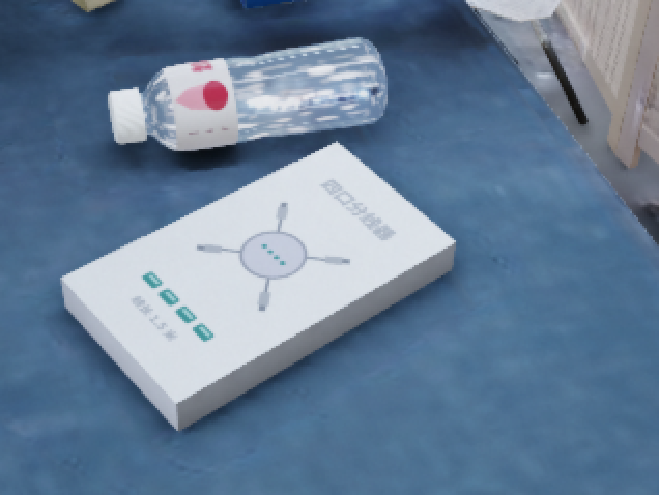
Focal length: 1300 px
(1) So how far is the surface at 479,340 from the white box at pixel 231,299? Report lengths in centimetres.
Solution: Roughly 14.0 centimeters in a straight line.
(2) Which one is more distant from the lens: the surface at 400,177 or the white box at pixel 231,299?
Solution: the surface at 400,177
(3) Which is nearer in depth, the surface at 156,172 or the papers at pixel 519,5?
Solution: Going with the surface at 156,172.
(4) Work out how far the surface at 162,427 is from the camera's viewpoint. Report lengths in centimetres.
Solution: Approximately 68.2 centimeters.
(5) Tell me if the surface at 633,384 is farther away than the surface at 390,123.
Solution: No.
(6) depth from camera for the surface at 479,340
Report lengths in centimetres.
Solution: Maybe 72.6 centimeters.
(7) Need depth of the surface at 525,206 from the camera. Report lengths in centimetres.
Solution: Roughly 80.5 centimeters.
